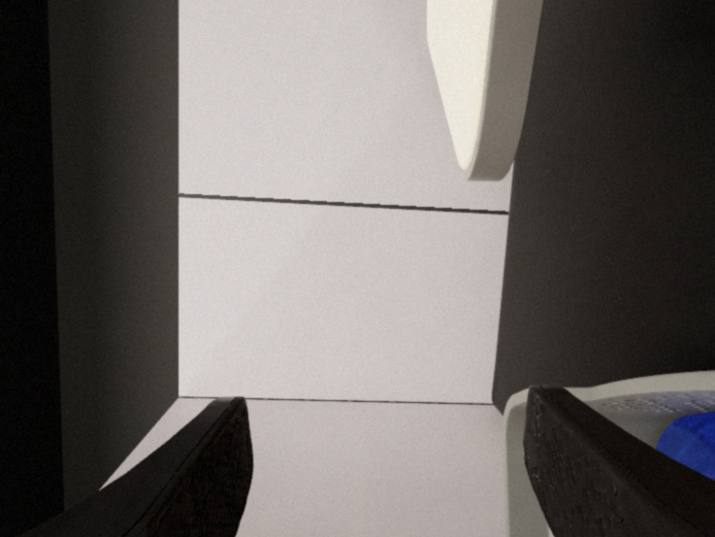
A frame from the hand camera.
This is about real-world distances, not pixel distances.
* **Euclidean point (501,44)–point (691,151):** 44.1 cm.
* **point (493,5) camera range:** 16.5 cm.
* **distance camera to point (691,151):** 50.3 cm.
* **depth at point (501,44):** 16.8 cm.
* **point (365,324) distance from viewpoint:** 105.7 cm.
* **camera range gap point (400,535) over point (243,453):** 50.3 cm.
